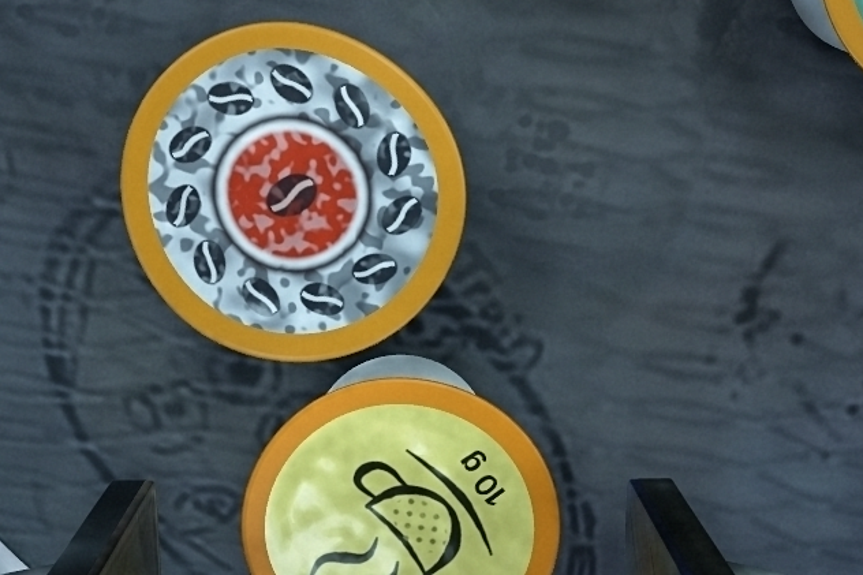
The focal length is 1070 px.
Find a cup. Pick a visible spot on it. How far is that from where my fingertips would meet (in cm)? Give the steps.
Where the fingertips would meet: at (392, 518), depth ≈ 18.0 cm
Cup: at (362, 178), depth ≈ 15.9 cm
Ahead = object depth - fingertip depth = 15.9 - 18.0 = -2.1 cm
Right of the fingertips ≈ -0.4 cm
Down from the fingertips ≈ -5.5 cm
Total distance = √(ahead² + right² + down²) = √((-2.1)² + (-0.4)² + (-5.5)²) = 5.9 cm
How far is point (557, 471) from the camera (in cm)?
21.5
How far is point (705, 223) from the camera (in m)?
0.205
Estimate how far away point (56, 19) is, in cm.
19.7
